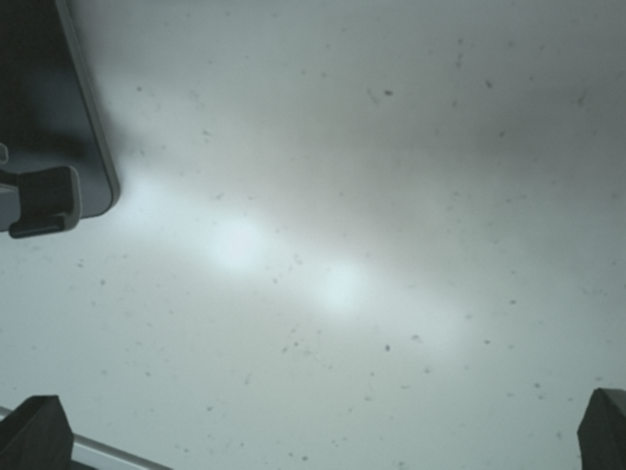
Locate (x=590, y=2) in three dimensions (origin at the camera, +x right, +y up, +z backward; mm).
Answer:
(84, 70, -161)

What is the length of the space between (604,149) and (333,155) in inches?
3.51

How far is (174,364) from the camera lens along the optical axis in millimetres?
210

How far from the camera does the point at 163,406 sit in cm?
21.6

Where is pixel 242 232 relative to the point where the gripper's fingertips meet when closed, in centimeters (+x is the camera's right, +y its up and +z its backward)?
(-2.7, 3.6, -9.0)

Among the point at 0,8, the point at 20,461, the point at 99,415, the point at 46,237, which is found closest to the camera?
the point at 20,461

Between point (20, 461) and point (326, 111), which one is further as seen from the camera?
point (326, 111)

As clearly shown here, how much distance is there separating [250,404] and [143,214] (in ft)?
0.284

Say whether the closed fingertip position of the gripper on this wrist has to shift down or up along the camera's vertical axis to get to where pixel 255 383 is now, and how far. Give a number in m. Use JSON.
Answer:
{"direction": "down", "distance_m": 0.024}

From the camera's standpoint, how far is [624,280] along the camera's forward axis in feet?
0.625

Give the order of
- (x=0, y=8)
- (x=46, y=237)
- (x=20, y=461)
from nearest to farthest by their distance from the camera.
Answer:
(x=20, y=461) → (x=0, y=8) → (x=46, y=237)

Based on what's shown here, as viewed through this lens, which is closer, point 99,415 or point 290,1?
point 290,1

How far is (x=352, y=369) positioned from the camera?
0.207 meters

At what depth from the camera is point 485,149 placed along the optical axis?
0.581ft

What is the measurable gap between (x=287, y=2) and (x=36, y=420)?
13.3cm

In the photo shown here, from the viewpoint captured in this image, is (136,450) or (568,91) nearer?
(568,91)

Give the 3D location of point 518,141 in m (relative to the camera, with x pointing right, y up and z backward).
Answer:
(0.068, 0.031, -0.176)

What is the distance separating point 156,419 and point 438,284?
0.413 feet

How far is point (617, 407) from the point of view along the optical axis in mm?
90

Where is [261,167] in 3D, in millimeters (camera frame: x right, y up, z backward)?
(-17, 23, -182)

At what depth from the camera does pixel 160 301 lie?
0.658ft

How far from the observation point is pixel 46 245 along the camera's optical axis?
0.639ft

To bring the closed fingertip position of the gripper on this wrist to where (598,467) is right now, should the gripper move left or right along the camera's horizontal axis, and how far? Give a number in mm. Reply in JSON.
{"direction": "right", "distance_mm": 49}

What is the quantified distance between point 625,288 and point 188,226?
0.158m

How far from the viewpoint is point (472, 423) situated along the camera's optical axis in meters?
0.213

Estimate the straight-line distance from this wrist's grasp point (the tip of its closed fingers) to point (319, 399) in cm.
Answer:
11.6
